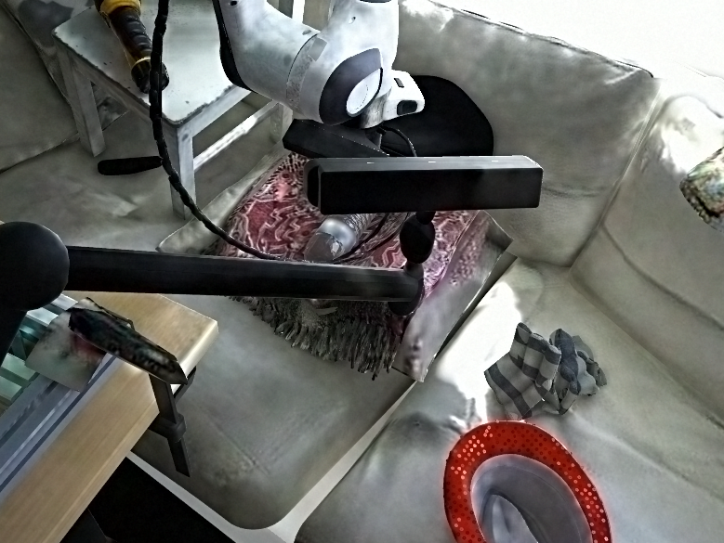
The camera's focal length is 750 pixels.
The distance from the black remote control @ (150, 161) to the striped cloth @ (538, 364) is 31.7 inches.
The surface at (281, 304) and the surface at (137, 314) are 15.2 inches apart.
From the lens, the striped cloth @ (538, 364) is about 44.4 inches away.
